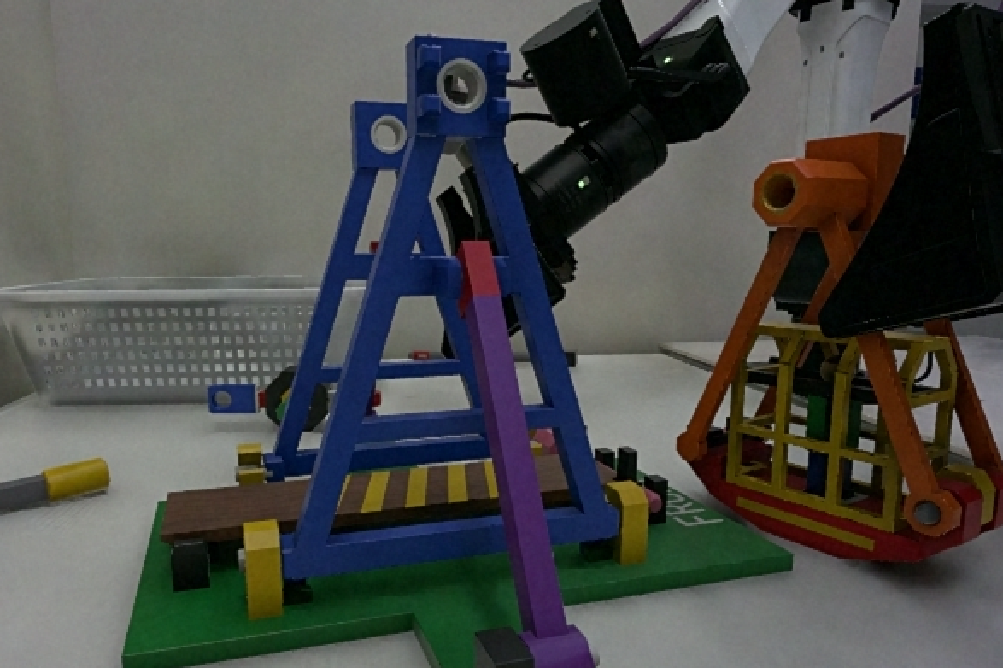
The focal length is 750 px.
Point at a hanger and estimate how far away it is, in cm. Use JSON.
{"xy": [832, 180], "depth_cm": 31.1}
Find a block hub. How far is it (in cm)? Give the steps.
Location: (245, 402)
Endpoints: (208, 398), (264, 398)
Apparent span = 264 - 208 = 56 px
Physical span ≈ 4.5 cm
Distance from the camera = focal length · physical span / apparent span = 750 · 4.5 / 56 = 60.3 cm
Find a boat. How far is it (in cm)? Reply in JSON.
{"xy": [814, 527], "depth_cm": 35.2}
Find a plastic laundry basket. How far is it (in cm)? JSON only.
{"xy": [106, 306], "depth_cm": 63.5}
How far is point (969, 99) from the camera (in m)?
0.250
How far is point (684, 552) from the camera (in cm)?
33.2
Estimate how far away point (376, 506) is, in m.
0.331
